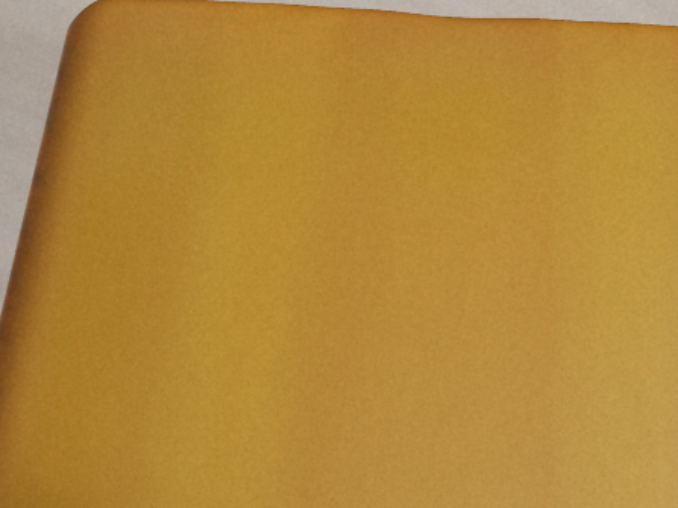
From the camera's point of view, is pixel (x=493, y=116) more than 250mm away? No.
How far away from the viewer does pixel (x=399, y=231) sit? 106mm.
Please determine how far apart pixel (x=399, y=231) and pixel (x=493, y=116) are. 13mm.
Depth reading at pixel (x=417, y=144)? 109mm.
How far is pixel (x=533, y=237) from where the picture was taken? 105mm.
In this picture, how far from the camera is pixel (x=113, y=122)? 111mm.
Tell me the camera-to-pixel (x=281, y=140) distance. 110mm.
